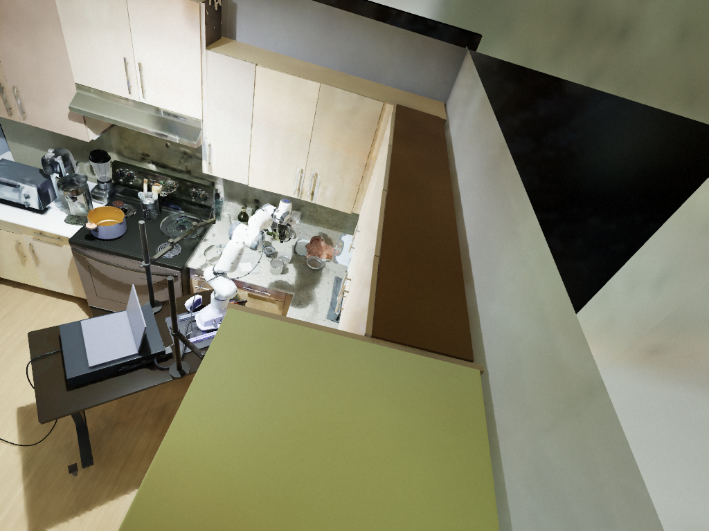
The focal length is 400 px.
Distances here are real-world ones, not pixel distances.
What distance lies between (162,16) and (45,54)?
0.81 meters

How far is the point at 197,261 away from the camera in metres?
2.88

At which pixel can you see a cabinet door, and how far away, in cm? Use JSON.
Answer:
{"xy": [169, 58], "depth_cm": 219.5}

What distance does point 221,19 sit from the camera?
2339 mm

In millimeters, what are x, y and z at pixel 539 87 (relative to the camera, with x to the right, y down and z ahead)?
(1108, -1071, 2386)

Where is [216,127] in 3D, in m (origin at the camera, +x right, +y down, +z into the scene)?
(-0.852, -0.852, 2.451)

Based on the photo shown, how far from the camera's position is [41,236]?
9.224ft

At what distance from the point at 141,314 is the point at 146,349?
247 millimetres

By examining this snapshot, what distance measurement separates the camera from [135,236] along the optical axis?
284.4cm

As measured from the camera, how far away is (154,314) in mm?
2580

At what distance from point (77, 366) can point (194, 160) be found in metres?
1.59

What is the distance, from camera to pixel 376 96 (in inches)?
90.09

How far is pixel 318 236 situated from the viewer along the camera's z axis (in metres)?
3.17

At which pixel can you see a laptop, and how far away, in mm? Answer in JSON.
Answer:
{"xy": [104, 337], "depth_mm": 2274}

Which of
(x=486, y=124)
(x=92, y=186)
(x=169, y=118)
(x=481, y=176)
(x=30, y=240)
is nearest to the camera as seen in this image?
(x=481, y=176)

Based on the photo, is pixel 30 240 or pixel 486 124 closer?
pixel 486 124

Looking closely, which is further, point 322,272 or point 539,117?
point 322,272

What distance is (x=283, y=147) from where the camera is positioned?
2490 millimetres

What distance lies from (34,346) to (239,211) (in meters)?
1.60
